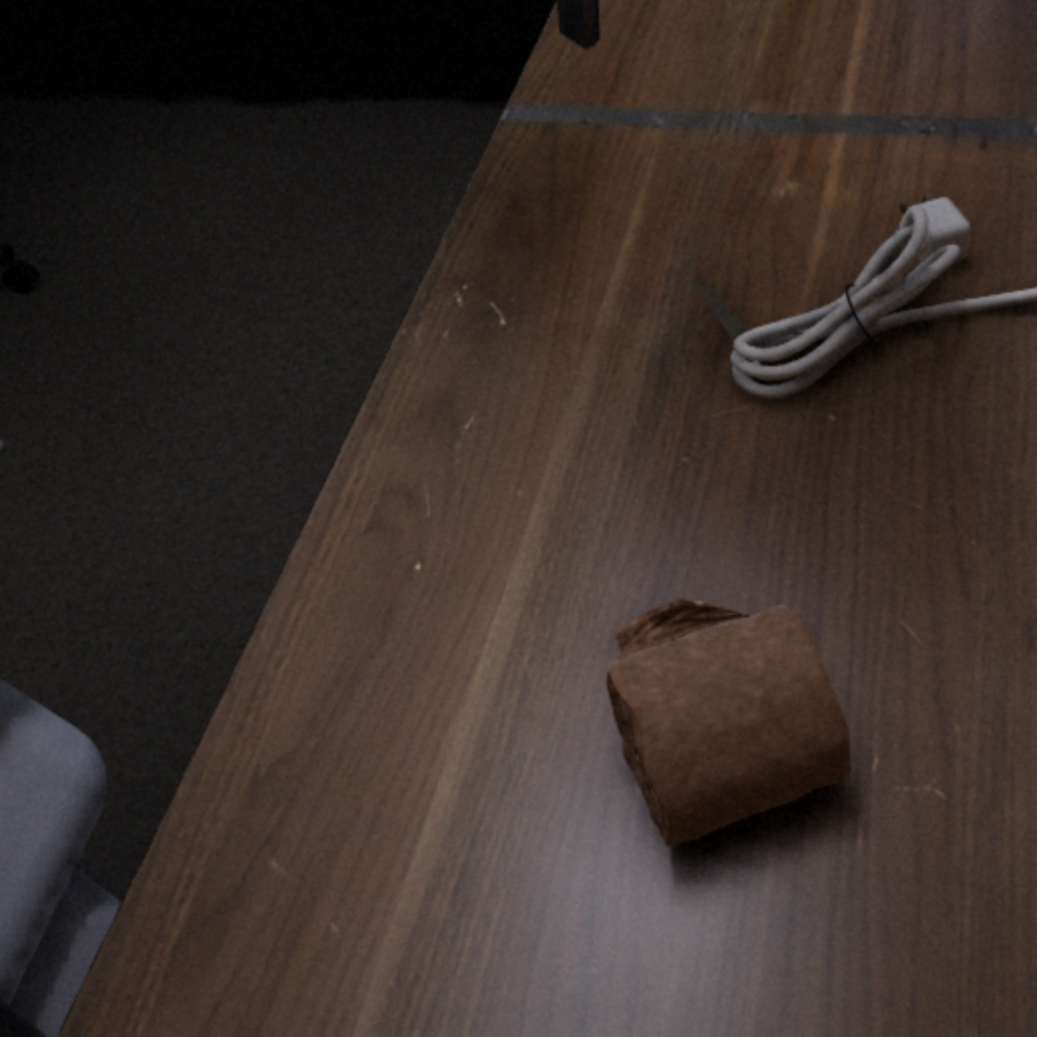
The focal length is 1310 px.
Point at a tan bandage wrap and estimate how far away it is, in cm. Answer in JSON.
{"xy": [749, 749], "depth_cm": 46.1}
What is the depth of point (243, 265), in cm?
224.5
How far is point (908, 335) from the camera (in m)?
0.661
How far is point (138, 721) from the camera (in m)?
1.629
